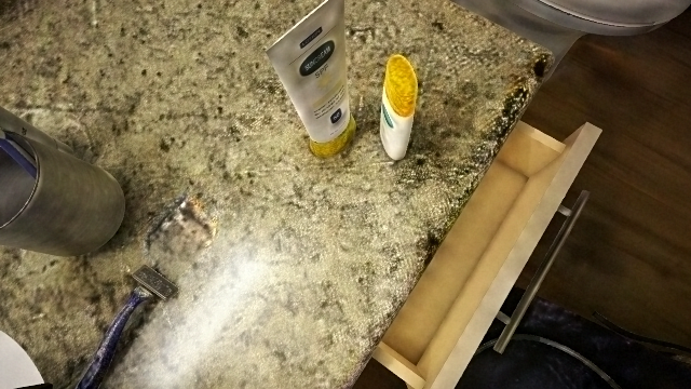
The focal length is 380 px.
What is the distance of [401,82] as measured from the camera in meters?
0.26

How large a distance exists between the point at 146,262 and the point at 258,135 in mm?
160

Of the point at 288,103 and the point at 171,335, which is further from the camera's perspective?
the point at 288,103

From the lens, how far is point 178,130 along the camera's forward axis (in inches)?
15.45

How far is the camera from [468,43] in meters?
0.40

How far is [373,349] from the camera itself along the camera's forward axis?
1.088 ft

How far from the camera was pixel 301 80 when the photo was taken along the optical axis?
10.28 inches

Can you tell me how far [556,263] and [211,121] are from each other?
111.4 centimetres

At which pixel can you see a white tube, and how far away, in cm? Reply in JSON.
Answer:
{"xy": [314, 89], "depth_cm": 27.7}

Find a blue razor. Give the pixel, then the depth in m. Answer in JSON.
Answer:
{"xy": [118, 326], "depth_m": 0.322}

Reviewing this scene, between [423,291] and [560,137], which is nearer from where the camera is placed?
[423,291]

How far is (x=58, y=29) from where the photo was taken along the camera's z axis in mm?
435

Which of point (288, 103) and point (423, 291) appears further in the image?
point (423, 291)

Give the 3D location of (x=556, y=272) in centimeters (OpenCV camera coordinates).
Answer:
(62.9, 23.3, 114.0)

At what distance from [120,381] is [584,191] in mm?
505

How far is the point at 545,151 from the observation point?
44.7cm

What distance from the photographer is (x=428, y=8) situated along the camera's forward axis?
413 millimetres

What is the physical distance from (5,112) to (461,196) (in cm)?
40.1

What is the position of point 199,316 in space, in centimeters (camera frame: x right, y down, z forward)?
(-13.1, 10.9, 34.3)
